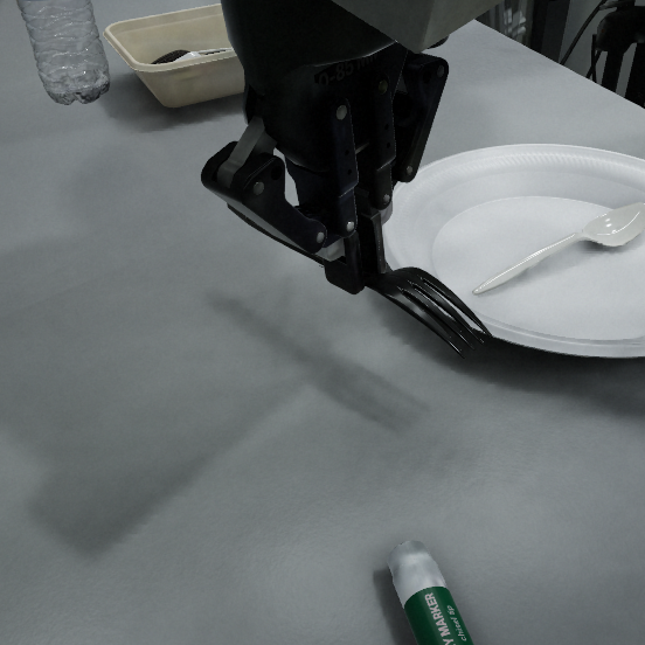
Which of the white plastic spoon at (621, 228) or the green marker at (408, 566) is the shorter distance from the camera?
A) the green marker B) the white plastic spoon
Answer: A) the green marker
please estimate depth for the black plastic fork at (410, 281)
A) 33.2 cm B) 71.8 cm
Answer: A) 33.2 cm
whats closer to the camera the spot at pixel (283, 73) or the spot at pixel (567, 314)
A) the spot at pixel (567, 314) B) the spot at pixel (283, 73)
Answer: B) the spot at pixel (283, 73)
